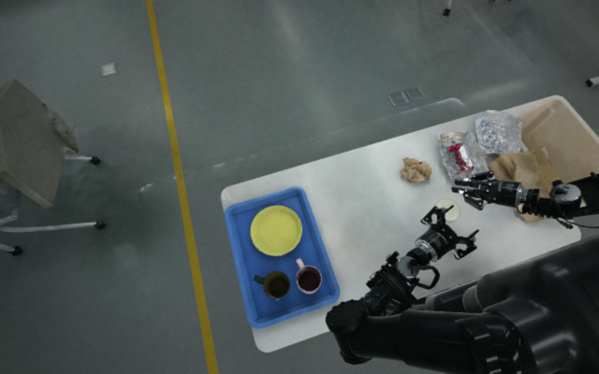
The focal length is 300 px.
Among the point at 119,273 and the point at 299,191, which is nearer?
the point at 299,191

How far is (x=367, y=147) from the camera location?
1.218 m

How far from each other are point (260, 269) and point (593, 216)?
2143mm

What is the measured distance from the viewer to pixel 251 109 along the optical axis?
2236 millimetres

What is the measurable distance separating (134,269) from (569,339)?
1954 mm

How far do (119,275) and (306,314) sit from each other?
1.359m

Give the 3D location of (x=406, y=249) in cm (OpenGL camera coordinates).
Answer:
(37.9, -22.0, -104.7)

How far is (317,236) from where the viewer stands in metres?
1.042

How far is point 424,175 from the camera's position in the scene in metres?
1.119

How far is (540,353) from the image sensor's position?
0.386 m

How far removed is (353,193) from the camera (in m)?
1.137

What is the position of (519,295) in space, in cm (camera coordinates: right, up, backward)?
(33.5, -16.6, -45.0)

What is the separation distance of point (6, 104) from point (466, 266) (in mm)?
2088

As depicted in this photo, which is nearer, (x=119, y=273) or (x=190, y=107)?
(x=119, y=273)

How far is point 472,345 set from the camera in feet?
1.342

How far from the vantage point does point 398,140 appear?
122.8cm
